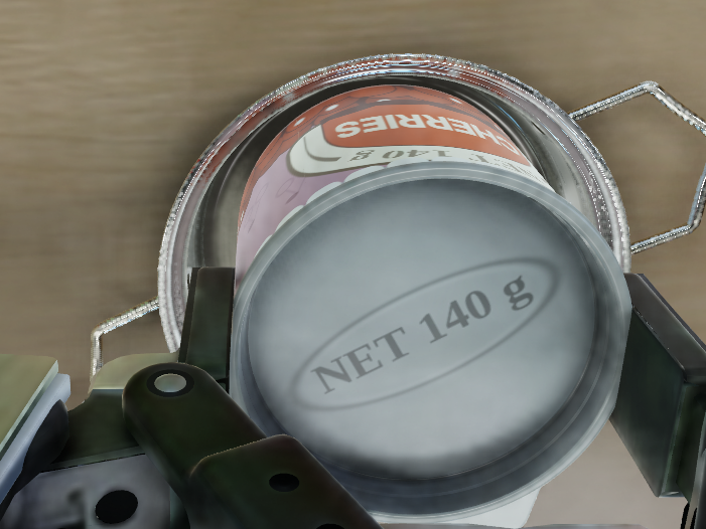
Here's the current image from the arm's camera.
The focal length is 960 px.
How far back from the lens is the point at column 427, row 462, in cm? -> Maybe 17.4 cm.
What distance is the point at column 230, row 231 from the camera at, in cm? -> Looks like 22.7 cm.
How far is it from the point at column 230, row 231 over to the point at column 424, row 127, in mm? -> It comes to 76 mm.
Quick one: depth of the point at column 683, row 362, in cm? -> Looks like 13.9 cm.
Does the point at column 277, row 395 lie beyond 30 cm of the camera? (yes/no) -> No.
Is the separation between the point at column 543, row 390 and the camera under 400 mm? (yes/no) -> Yes.
